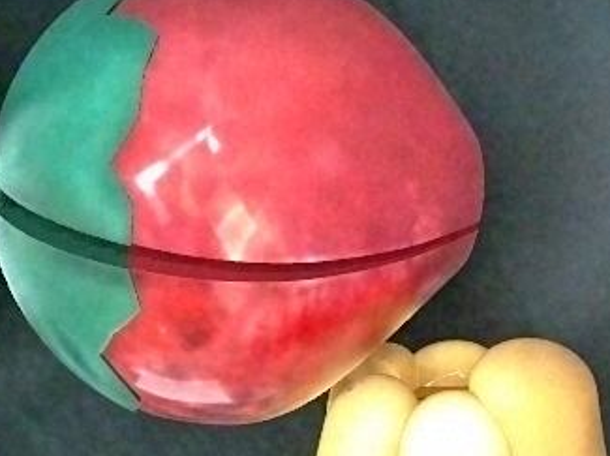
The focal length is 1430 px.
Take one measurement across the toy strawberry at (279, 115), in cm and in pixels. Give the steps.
Real span ≈ 4.8 cm
Edge pixels: (9, 89), (476, 135)
Apparent span = √((476 − 9)² + (135 − 89)²) = 469 px
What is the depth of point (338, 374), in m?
0.149
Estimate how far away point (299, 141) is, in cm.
13.2
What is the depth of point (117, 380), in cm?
14.0
